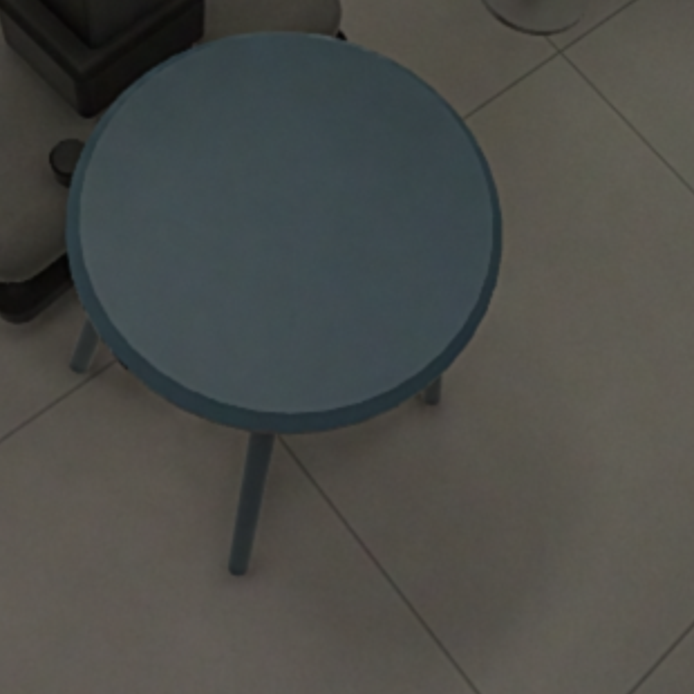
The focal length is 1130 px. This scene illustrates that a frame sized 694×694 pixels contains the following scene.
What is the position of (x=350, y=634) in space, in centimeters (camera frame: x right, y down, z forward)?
(0.6, 28.0, 119.7)

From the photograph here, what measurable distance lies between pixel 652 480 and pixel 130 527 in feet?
1.84

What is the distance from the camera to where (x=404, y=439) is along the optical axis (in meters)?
1.26

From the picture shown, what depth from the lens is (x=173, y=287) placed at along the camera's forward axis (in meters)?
0.80

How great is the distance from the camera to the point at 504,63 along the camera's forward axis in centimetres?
142.0

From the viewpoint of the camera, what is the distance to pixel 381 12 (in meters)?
1.42

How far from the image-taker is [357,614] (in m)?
1.20

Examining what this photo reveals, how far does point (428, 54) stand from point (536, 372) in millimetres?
432

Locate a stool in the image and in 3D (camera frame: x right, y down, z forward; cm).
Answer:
[341,222], at (-0.4, -9.1, 82.5)

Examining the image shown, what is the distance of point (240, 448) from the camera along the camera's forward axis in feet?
4.06

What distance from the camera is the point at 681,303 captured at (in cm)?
134.8

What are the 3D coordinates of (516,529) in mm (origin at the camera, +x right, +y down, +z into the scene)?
(182, 190, 1246)

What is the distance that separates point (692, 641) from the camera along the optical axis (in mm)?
1234
